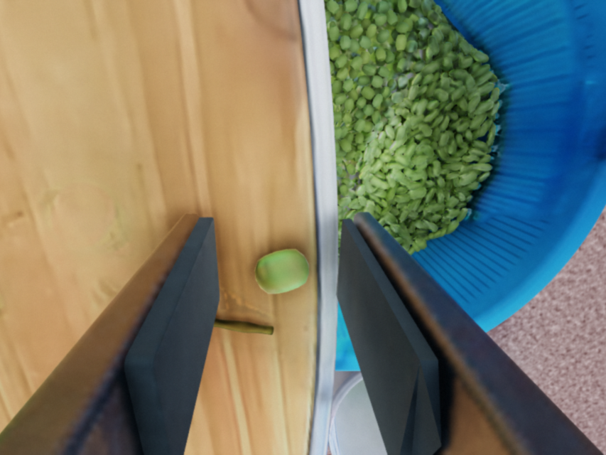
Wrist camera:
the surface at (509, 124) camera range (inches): 14.0
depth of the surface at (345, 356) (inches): 12.6
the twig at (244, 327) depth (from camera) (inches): 3.5
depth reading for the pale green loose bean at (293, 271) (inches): 3.2
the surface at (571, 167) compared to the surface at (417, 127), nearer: surface at (571, 167)
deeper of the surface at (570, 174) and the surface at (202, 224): surface at (570, 174)
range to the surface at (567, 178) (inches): 12.1
